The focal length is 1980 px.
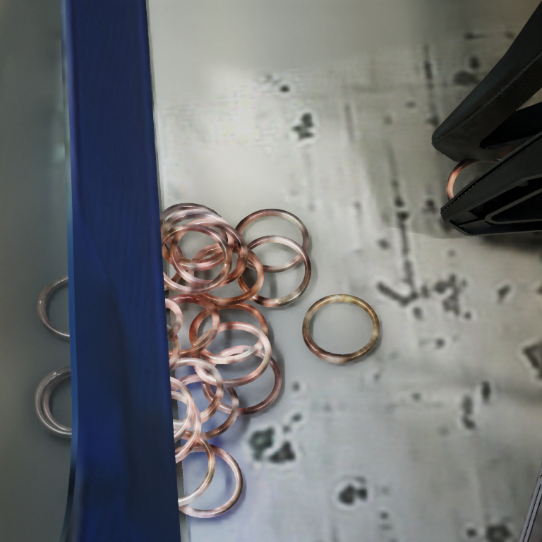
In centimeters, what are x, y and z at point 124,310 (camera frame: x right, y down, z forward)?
(-2.7, 0.7, 36.0)

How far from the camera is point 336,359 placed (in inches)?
20.37

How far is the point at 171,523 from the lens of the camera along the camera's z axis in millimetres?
350

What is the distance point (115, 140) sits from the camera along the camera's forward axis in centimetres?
38.1

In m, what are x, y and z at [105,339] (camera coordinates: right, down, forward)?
(-0.029, 0.012, 0.349)

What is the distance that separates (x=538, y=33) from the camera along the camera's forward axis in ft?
1.631

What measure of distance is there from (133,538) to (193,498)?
156mm

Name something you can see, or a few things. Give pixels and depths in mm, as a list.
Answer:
- copper ring [456, 172]: 535 mm

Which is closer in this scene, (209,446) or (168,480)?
(168,480)

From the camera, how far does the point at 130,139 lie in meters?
0.388

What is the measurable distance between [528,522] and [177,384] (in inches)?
6.92

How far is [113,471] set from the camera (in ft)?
1.102

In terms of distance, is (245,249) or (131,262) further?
(245,249)

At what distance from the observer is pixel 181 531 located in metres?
0.492

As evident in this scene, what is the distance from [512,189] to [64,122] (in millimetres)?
175

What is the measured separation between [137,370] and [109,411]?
17 millimetres

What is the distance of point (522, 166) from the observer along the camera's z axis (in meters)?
0.493

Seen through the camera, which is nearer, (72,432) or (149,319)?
(72,432)
